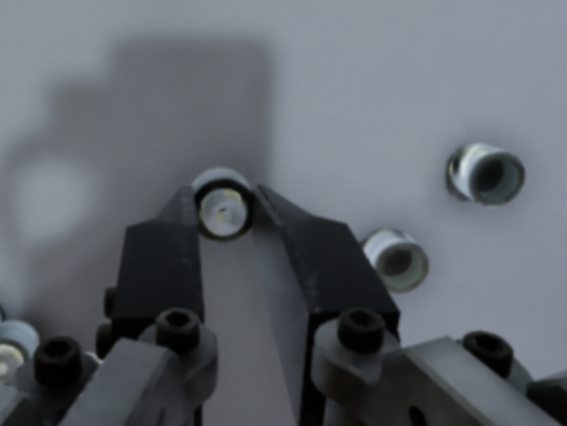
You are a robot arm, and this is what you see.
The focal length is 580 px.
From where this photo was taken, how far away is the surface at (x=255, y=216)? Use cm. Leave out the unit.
12.6
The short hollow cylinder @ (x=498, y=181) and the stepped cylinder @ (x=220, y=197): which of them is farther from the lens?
short hollow cylinder
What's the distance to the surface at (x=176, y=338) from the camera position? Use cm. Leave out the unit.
6.5
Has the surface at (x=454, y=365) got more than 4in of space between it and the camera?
No
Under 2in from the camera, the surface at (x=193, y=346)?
No
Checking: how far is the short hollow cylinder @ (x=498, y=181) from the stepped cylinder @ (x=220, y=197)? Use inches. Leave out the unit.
3.2
